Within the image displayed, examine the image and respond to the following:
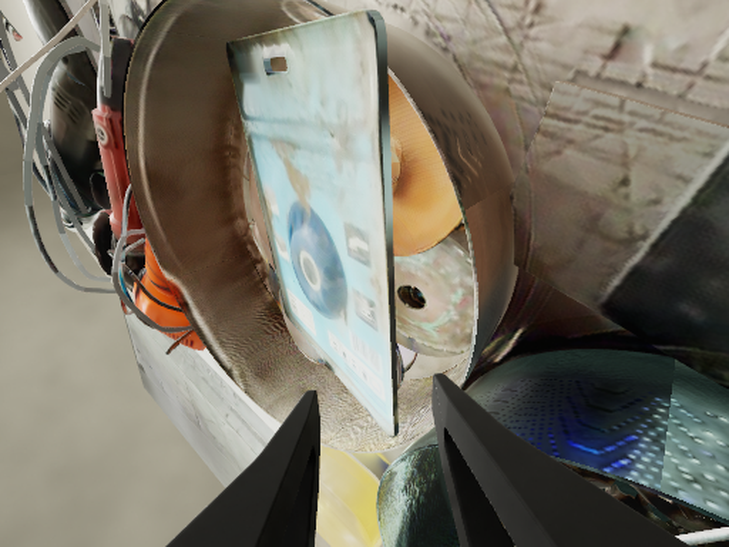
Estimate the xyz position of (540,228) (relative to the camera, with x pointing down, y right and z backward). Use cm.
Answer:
(-2.2, 8.8, -18.2)

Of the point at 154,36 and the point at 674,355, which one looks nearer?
the point at 674,355

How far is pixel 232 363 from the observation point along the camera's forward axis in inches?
12.94

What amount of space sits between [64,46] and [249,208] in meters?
0.190

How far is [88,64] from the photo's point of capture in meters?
0.388

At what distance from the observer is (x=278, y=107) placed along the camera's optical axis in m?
0.188

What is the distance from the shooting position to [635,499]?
0.211 meters

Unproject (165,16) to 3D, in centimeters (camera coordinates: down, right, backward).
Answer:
(-13.9, -10.7, -19.7)

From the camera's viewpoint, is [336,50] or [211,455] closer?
[336,50]

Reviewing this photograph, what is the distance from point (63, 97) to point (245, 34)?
0.946 feet

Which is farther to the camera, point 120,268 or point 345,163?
point 120,268

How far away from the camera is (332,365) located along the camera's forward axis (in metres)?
0.259

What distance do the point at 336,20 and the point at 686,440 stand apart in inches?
7.64

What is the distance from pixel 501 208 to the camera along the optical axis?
17.2 cm

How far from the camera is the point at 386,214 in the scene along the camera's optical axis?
0.137m

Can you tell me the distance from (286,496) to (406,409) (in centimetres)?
20.3

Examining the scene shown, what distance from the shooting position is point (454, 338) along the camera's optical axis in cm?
24.6
